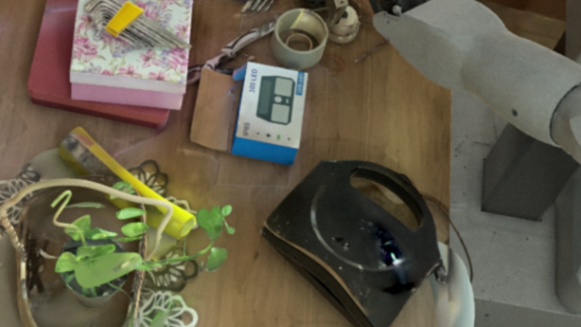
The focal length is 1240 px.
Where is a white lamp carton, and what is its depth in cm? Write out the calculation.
Position in the image: (277, 94)
Endpoints: (196, 99), (302, 120)
Apparent size = √((302 - 196)² + (120 - 99)²) = 108 px
Actual size ≈ 17.6 cm
Depth = focal length × actual size / apparent size = 1240 × 17.6 / 108 = 202.1 cm
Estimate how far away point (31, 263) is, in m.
1.854
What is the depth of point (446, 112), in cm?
202.4
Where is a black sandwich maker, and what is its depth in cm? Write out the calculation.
Position in the image: (337, 247)
Endpoints: (304, 176), (418, 289)
Apparent size = √((418 - 304)² + (289 - 176)²) = 161 px
Actual size ≈ 23.5 cm
Depth = focal length × actual size / apparent size = 1240 × 23.5 / 161 = 181.0 cm
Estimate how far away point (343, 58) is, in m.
2.068
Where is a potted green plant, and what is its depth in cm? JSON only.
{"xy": [90, 257], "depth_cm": 165.2}
